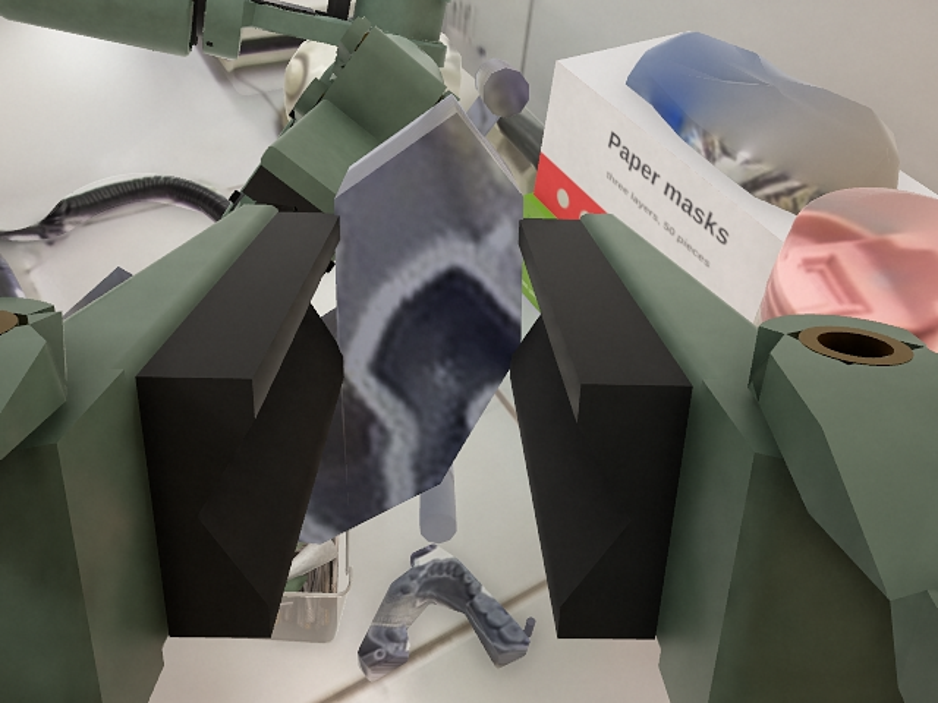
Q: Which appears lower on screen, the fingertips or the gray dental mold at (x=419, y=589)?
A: the gray dental mold at (x=419, y=589)
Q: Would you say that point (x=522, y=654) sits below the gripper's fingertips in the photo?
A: yep
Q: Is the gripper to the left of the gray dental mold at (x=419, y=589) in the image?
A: nope
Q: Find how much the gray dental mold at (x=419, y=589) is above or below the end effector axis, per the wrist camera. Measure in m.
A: down 0.235 meters
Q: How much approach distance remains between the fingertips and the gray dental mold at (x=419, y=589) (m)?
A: ~0.243 meters
